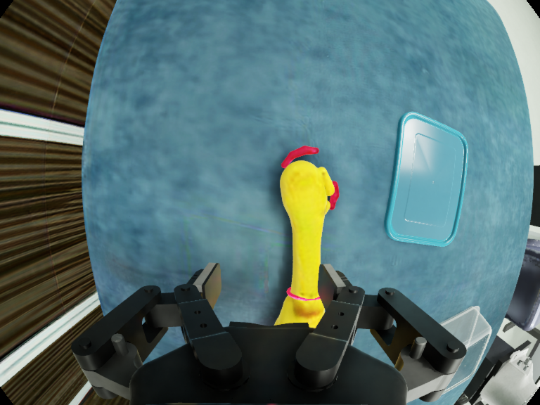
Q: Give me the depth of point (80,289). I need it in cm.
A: 46.8
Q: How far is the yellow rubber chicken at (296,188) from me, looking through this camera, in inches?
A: 7.1
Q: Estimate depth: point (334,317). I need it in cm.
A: 7.2
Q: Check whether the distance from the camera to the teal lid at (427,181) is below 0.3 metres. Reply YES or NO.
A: YES
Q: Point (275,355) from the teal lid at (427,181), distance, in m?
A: 0.233
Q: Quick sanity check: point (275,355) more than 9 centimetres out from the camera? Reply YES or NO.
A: NO
